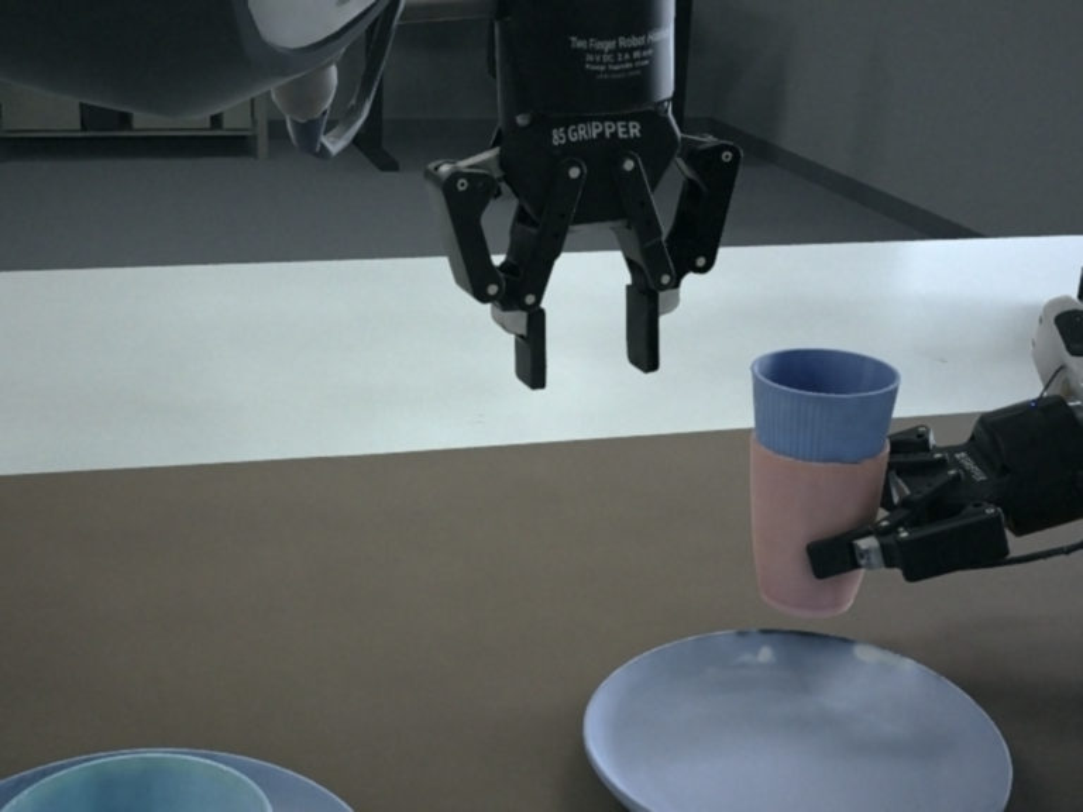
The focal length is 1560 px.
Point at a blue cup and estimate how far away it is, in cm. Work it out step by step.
Location: (839, 417)
Edges: (753, 406), (893, 406)
Span in pixels = 893 - 753 = 140 px
True span ≈ 7.7 cm
Depth = focal length · true span / span in pixels = 1560 · 7.7 / 140 = 85.8 cm
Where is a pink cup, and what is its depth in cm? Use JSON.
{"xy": [853, 489], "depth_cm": 86.4}
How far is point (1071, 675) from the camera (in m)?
0.944
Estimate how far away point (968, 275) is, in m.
1.868
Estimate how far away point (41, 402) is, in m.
1.316
